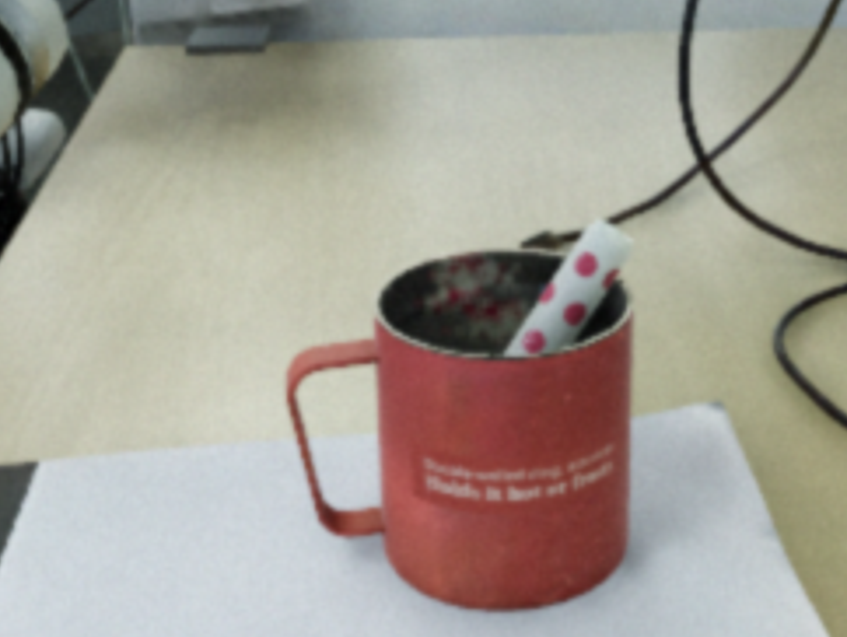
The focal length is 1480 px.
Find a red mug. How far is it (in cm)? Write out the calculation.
Position in the image: (526, 530)
Edges: (460, 252), (460, 609)
Size in the image = 609 - 252 = 357 px
Actual size: about 12.1 cm
Depth = focal length * actual size / size in the image = 1480 * 12.1 / 357 = 50.2 cm
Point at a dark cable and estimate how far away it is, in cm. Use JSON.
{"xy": [687, 110], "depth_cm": 69.2}
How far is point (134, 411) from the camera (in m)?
0.624
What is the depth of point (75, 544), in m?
0.523
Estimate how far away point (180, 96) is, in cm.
102.4
